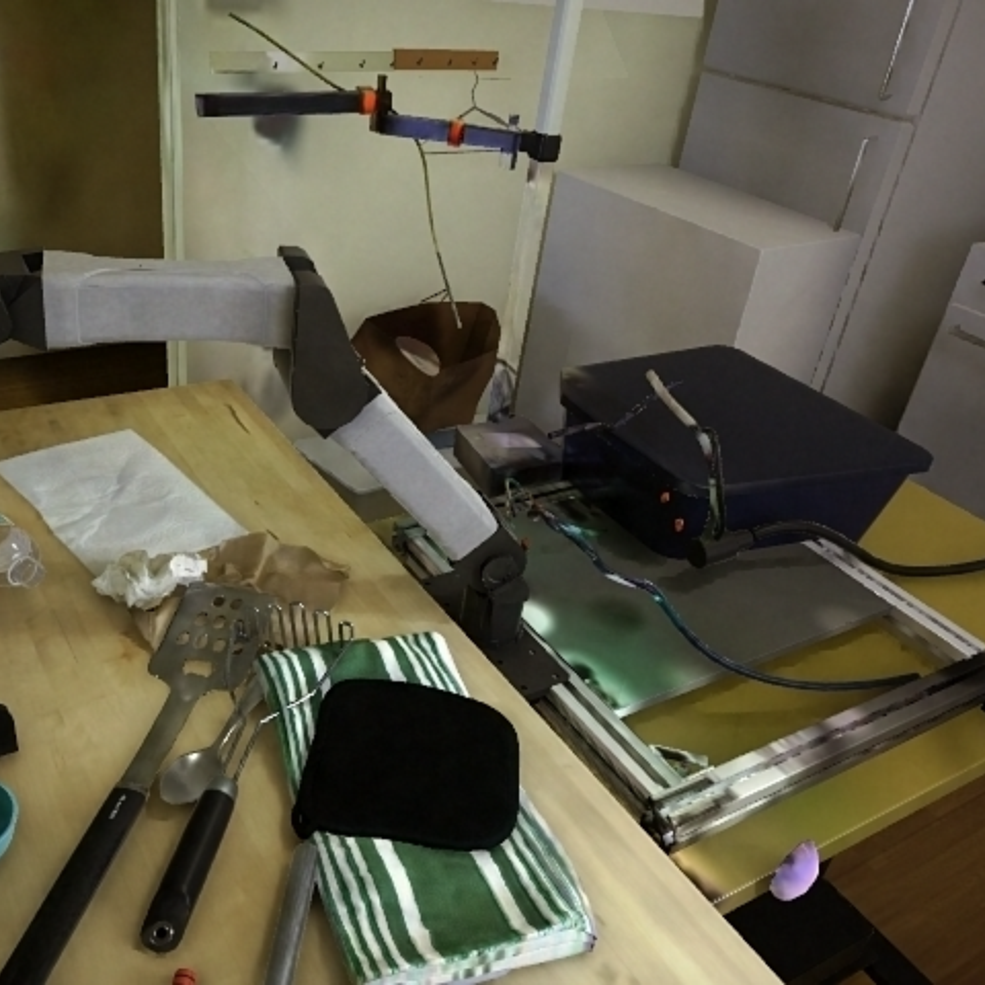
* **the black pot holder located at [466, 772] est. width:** 166 mm
